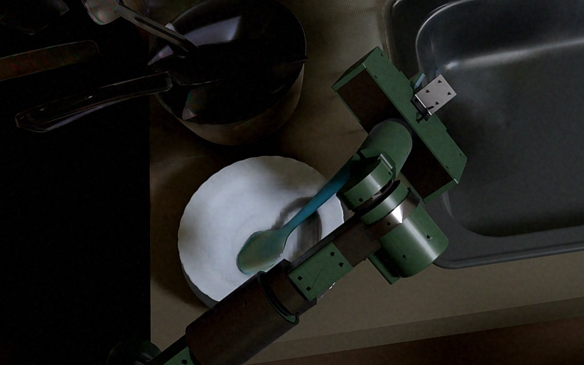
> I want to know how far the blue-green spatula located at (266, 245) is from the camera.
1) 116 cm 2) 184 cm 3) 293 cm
1) 116 cm
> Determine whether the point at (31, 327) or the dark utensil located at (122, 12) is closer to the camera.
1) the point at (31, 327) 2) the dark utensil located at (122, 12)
2) the dark utensil located at (122, 12)
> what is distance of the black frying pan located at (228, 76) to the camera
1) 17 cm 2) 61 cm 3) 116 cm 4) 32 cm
3) 116 cm
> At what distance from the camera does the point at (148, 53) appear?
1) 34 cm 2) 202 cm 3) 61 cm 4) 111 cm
2) 202 cm
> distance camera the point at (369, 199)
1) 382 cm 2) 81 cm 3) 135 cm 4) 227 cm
2) 81 cm
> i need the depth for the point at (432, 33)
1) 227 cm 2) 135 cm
2) 135 cm
